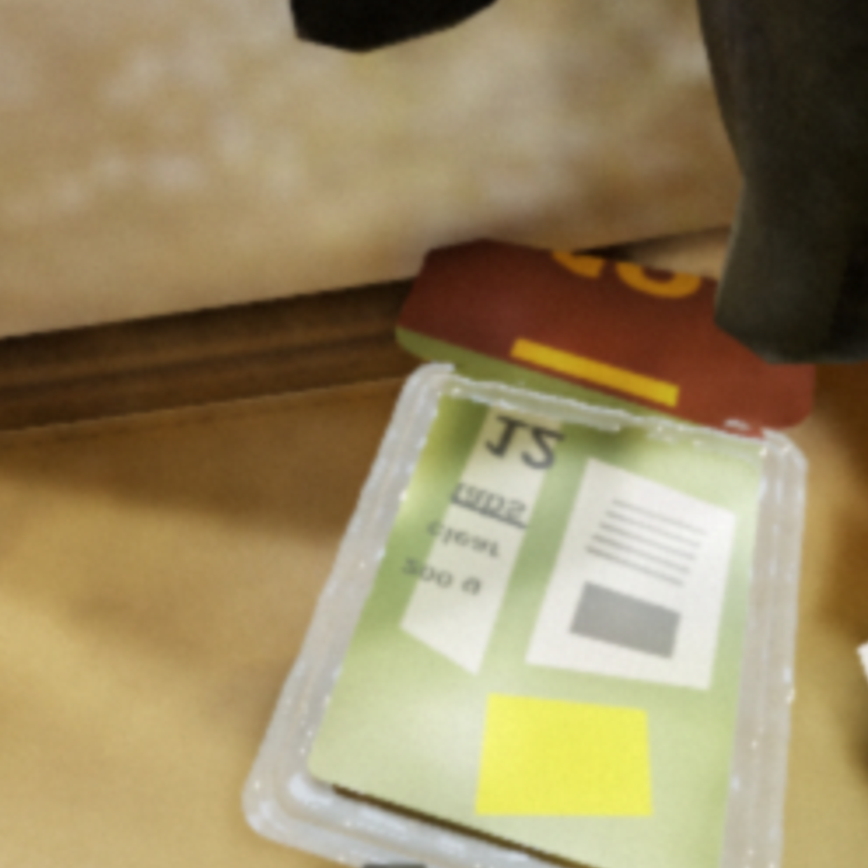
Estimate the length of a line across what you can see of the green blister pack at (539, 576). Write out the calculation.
Physical span ≈ 8.8 cm
Edge pixels: (354, 516), (793, 660)
Apparent span = √((793 - 354)² + (660 - 516)²) = 462 px
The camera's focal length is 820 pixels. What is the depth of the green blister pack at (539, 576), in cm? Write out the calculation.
Depth = focal length × physical span / apparent span = 820 × 8.8 / 462 = 15.6 cm
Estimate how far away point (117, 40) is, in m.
0.122
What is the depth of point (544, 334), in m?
0.191
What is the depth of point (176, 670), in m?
0.168
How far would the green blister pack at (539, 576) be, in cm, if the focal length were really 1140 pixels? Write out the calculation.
Depth = focal length × physical span / apparent span = 1140 × 8.8 / 462 = 21.7 cm
